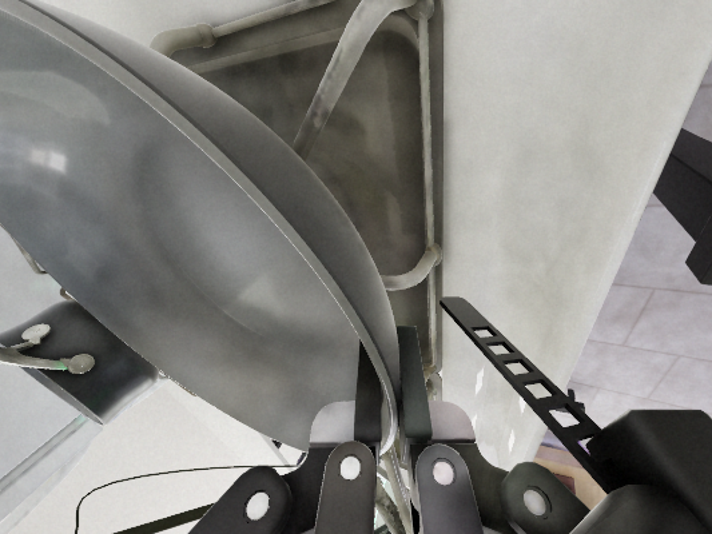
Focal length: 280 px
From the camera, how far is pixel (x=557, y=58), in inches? 3.2 in.
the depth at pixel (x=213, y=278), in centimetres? 17.7 cm.
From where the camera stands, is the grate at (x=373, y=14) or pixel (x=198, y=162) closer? The grate at (x=373, y=14).
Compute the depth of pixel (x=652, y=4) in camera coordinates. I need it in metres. 0.064 m.
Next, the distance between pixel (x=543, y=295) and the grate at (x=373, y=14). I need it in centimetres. 12.7 cm.
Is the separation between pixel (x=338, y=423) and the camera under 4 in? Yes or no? Yes.
